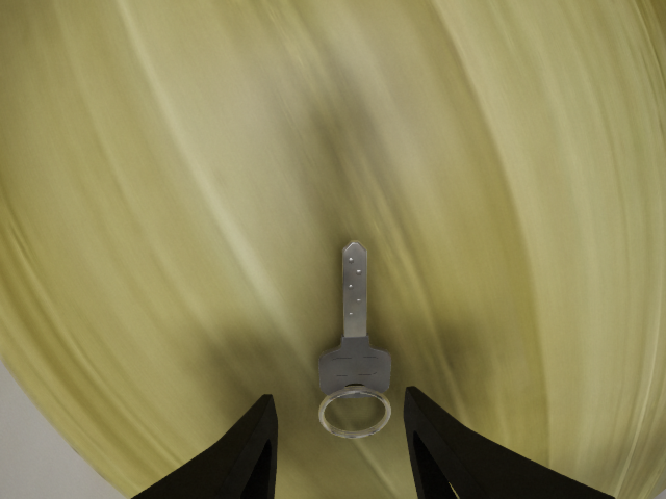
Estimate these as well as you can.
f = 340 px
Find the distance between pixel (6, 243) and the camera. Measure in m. Roughly 0.105 m from the viewpoint.
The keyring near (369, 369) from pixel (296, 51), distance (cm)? Roughly 10.7 cm.
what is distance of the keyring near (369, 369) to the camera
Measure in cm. The camera is 11.7 cm from the keyring near (369, 369).
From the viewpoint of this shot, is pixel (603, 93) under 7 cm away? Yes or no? No.
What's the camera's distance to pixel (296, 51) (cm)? The camera is 8.8 cm from pixel (296, 51).
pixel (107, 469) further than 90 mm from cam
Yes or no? Yes.
